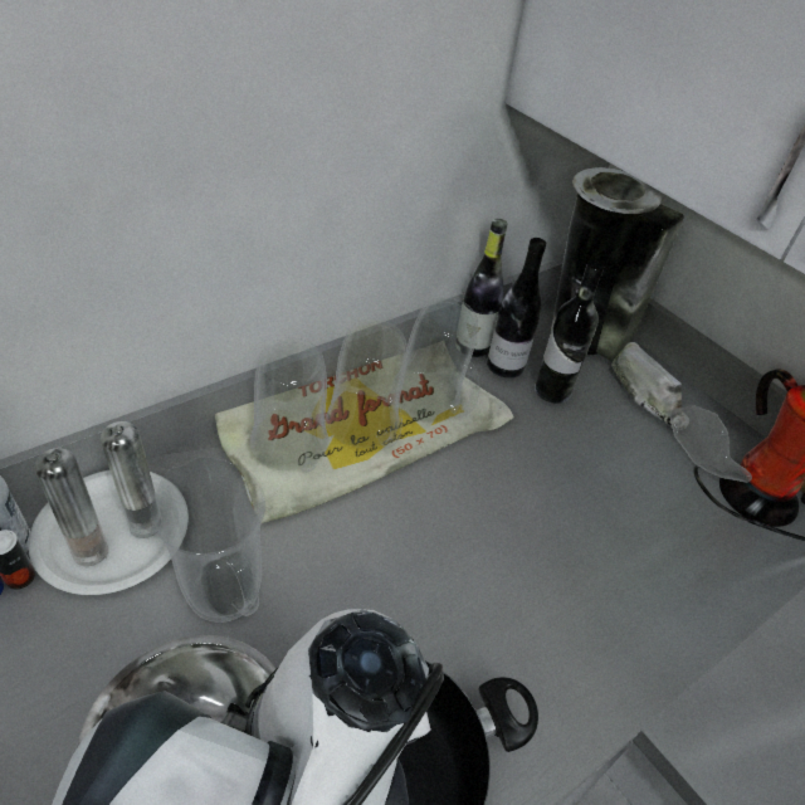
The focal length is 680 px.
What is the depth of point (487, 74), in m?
1.095
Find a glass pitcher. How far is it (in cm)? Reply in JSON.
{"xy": [227, 527], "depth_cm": 97.8}
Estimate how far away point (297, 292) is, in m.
1.149
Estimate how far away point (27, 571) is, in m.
0.968
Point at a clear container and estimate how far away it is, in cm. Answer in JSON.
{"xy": [445, 344], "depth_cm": 114.3}
